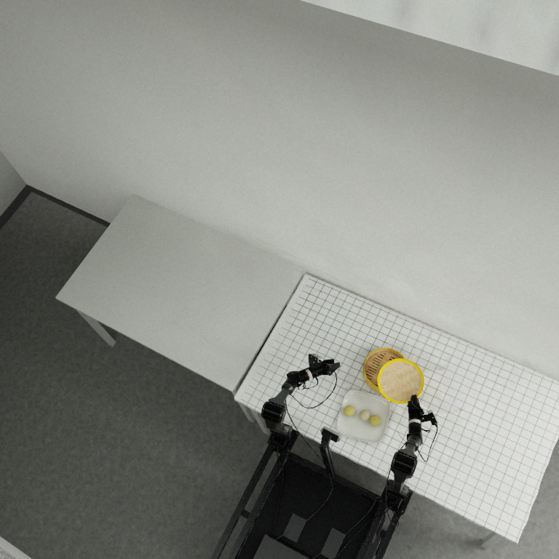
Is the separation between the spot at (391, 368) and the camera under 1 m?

nope

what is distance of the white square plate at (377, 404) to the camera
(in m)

~3.29 m

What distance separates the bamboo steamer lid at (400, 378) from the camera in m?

~3.22 m

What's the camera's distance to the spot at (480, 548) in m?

~3.63 m

